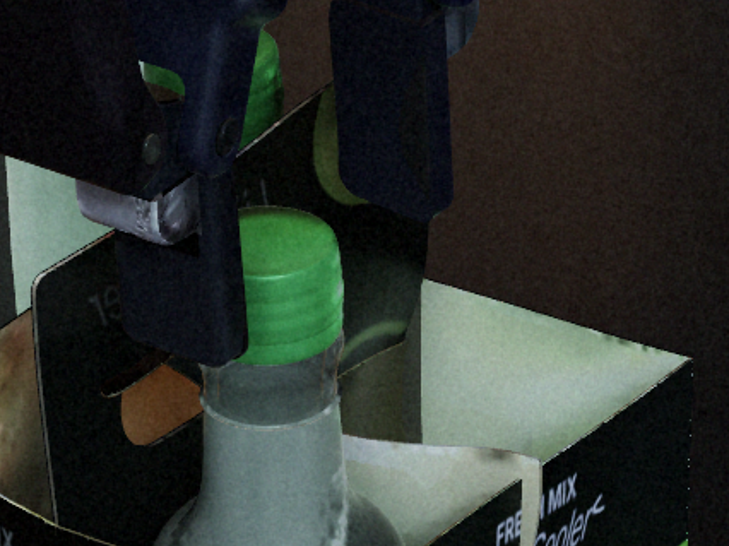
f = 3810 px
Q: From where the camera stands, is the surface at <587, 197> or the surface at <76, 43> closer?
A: The surface at <76, 43>.
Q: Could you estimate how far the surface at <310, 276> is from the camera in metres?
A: 0.628 m.
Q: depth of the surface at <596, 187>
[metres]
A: 1.007 m.
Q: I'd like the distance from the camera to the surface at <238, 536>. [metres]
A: 0.652 m.
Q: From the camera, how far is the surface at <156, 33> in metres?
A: 0.584 m.
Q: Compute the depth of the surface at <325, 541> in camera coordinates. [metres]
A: 0.653 m.
